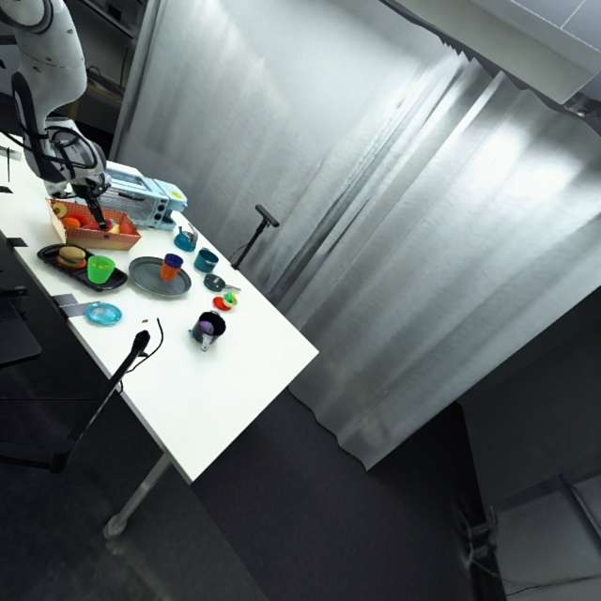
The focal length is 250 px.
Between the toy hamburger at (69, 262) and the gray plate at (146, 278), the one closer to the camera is the toy hamburger.
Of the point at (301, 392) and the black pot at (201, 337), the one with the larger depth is the point at (301, 392).
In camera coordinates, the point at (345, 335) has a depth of 187.4 cm.
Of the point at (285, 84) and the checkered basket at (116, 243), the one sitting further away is the point at (285, 84).
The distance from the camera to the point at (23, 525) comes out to 92.8 cm.
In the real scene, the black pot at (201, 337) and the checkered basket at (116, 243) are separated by 56.4 cm, point to point.
